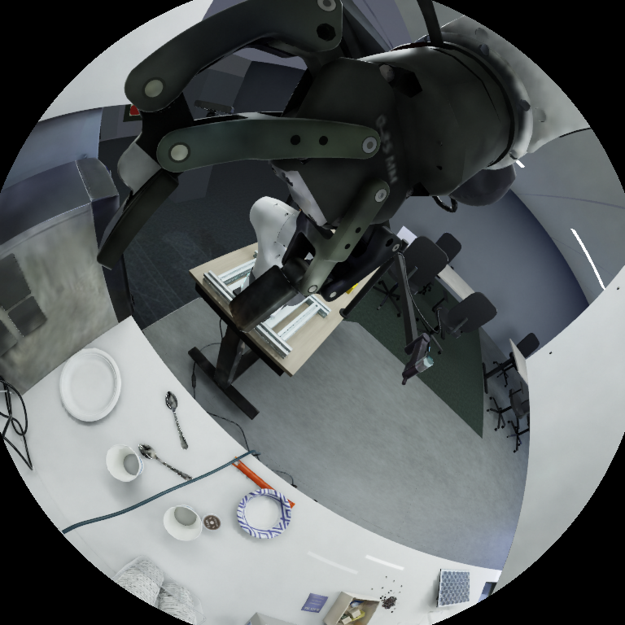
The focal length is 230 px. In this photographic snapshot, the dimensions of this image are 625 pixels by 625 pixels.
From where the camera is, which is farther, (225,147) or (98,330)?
(98,330)

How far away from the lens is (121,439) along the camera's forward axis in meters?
0.401

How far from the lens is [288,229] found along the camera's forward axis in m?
0.580

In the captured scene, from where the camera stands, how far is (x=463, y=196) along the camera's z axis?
0.593 ft

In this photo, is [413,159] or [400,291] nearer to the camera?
[413,159]

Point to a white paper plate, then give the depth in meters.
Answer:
(89,388), 0.417 meters

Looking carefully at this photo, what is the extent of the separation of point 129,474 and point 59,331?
424 millimetres

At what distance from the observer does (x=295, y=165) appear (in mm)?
64

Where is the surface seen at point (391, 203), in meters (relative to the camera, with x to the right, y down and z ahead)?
(0.038, -0.053, 0.098)

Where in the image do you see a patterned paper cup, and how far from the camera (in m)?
(183,519), 0.347 m

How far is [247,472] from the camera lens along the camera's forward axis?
51.0cm

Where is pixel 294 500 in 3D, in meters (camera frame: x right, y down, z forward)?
(-0.053, 0.544, 0.513)

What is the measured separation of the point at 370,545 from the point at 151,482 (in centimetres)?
70.1

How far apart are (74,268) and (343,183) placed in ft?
2.050

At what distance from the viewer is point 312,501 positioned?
0.527 meters

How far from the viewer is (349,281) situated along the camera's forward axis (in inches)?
5.16

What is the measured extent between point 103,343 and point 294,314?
0.745 m

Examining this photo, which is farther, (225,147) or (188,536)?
(188,536)

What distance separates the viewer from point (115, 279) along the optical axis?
0.476 meters
